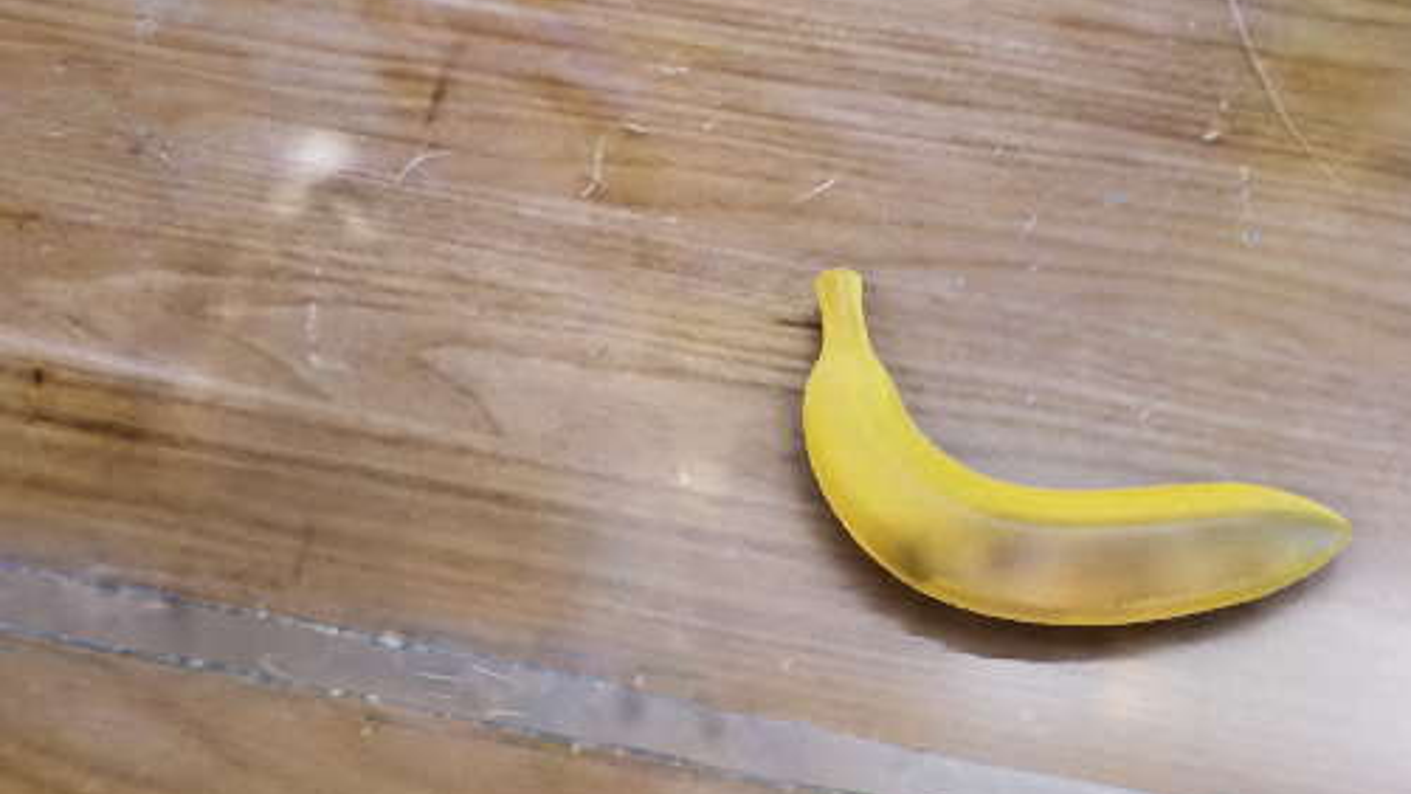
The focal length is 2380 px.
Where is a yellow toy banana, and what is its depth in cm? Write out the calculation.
Position in the image: (1127, 564)
Edge pixels: (805, 390), (1234, 605)
Size in pixels = sqrt((1234 - 805)**2 + (605 - 390)**2) = 480 px
Real size ~ 14.2 cm
Distance = focal length * real size / size in pixels = 2380 * 14.2 / 480 = 70.4 cm
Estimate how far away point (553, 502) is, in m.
0.730
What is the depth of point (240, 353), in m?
0.748
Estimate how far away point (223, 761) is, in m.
0.705
